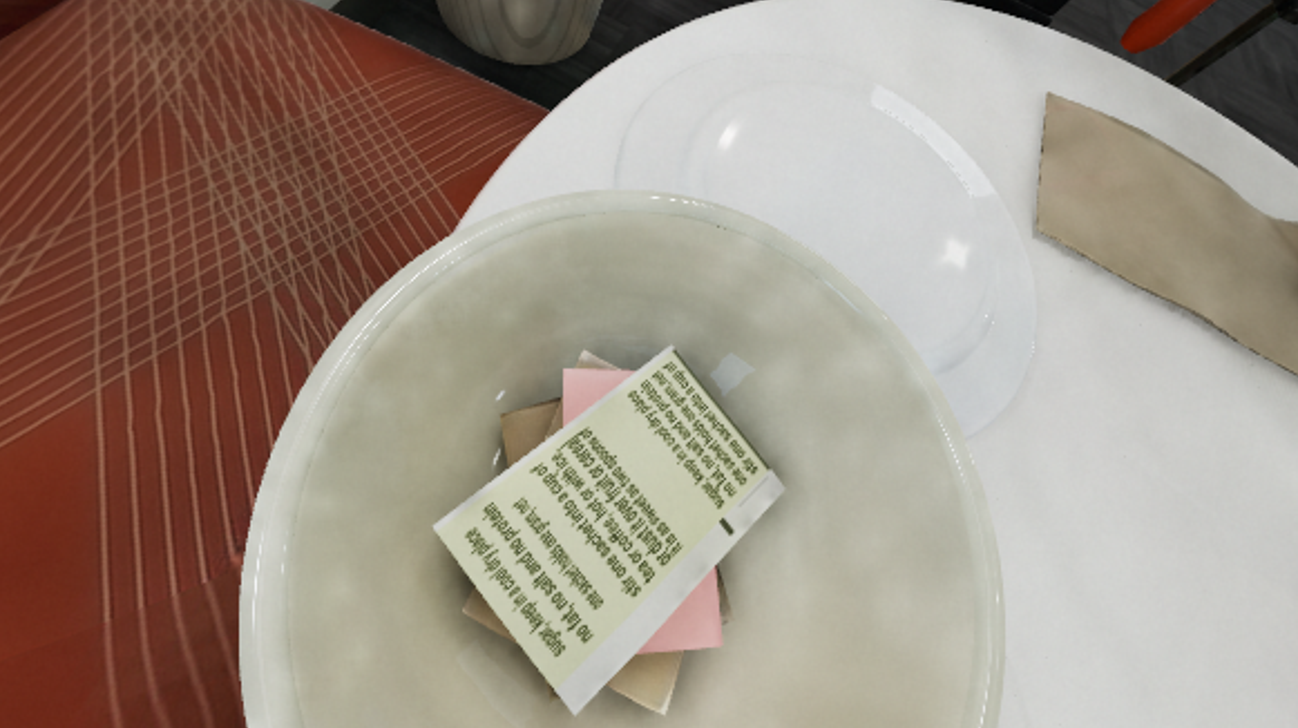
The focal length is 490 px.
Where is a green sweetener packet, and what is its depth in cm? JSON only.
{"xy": [619, 470], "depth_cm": 11.2}
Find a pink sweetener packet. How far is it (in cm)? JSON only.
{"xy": [686, 633], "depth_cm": 10.3}
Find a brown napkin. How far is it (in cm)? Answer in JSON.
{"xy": [1249, 260], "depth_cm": 25.3}
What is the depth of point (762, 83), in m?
0.22
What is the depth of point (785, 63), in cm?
23.4
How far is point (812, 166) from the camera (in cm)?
20.0
